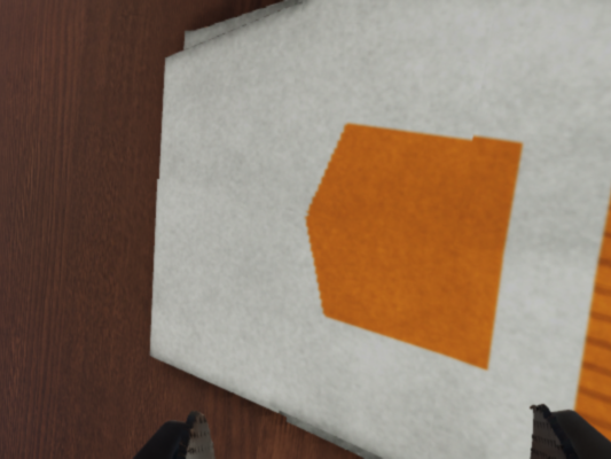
Distance of the surface at <494, 335> from the lens?
1: 0.12m
2: 0.07m
3: 0.43m
4: 0.23m
4: 0.23m
What's the z-distance of the surface at <566, 191> from the camera?
1: 0.12m
2: 0.40m
3: 0.06m
4: 0.21m
4: 0.21m
For this image, determine the depth of the surface at <132, 39>.
1: 0.39m
2: 0.19m
1: 0.39m
